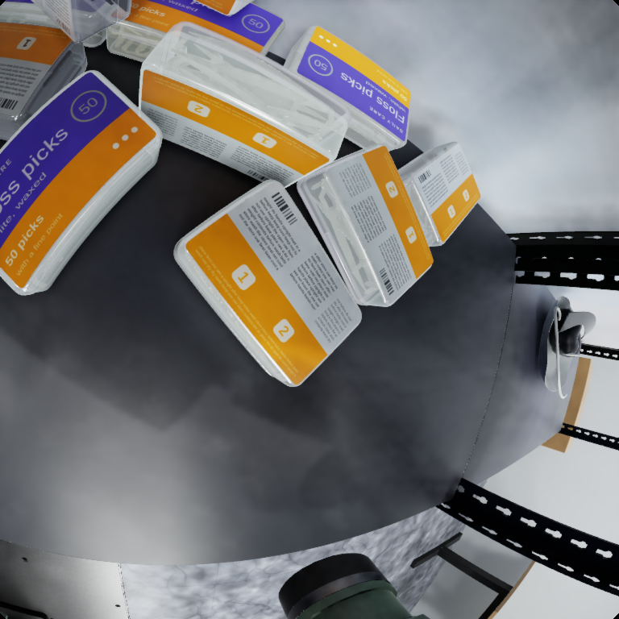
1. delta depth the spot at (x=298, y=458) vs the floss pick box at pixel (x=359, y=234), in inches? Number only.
1.2
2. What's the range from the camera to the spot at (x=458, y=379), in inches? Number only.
10.6
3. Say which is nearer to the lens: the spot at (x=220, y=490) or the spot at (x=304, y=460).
spot at (x=220, y=490)
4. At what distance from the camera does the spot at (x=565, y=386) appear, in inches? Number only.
26.4
